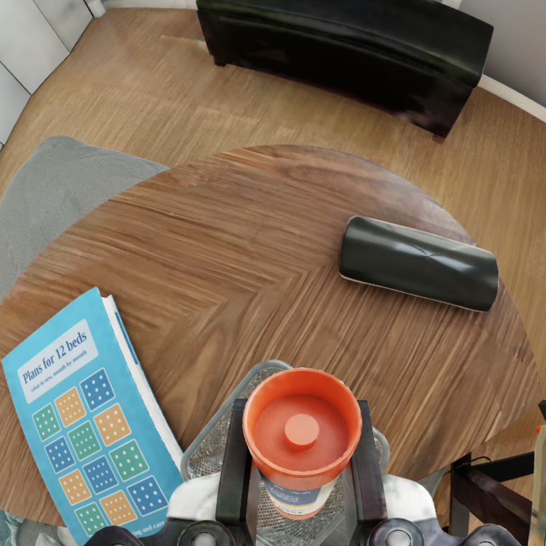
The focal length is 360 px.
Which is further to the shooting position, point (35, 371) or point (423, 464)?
point (35, 371)

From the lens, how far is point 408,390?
0.288 meters

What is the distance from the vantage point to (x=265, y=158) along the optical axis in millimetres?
378

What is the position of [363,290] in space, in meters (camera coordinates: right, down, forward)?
(0.083, 0.015, 0.321)

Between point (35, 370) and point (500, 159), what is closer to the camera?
point (35, 370)

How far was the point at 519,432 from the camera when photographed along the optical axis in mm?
1099

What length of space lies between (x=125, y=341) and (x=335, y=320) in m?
0.204

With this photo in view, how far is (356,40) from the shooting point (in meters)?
1.136

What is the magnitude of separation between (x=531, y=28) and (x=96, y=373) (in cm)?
190.6

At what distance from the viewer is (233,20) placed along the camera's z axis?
4.230 feet

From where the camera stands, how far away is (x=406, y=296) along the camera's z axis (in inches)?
12.37

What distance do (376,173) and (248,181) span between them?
0.134 metres

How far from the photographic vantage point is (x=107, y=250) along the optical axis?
370mm

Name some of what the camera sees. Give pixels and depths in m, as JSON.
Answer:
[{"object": "glue stick", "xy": [298, 427], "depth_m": 0.078}, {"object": "black glasses case", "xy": [359, 258], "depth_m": 0.296}, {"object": "grey mesh bin", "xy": [280, 367], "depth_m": 0.203}]

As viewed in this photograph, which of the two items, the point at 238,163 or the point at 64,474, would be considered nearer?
the point at 64,474

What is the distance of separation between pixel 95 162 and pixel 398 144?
3.991 feet

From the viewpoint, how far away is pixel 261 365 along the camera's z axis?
204 mm

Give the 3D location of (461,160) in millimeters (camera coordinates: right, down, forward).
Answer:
(833, -523, 1412)
